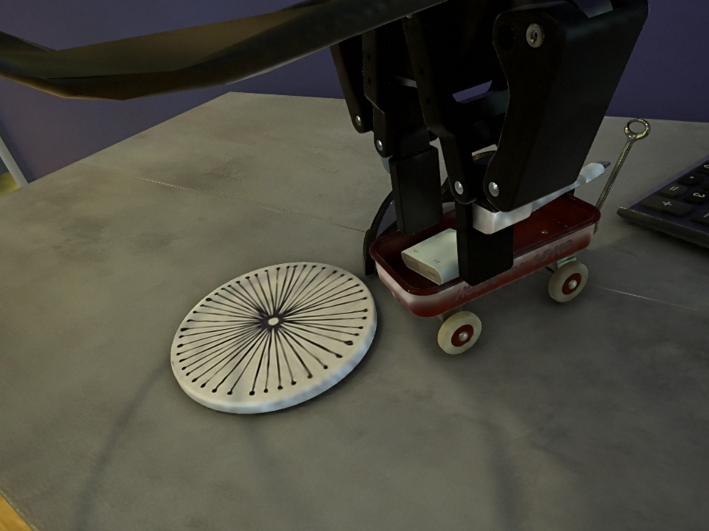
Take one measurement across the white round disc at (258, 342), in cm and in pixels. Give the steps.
Real size: about 10.1 cm
Edge pixels: (172, 371), (375, 304)
Size in pixels = sqrt((375 - 172)^2 + (371 - 304)^2) = 214 px
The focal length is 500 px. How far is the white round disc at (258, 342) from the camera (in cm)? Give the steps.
Depth = focal length * real size / size in pixels = 500 * 10.1 / 214 = 23.6 cm
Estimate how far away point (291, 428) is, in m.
0.207
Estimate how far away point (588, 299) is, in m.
0.242
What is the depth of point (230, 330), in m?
0.253
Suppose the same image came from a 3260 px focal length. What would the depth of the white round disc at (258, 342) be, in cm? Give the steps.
Depth = focal length * real size / size in pixels = 3260 * 10.1 / 214 = 153.9 cm
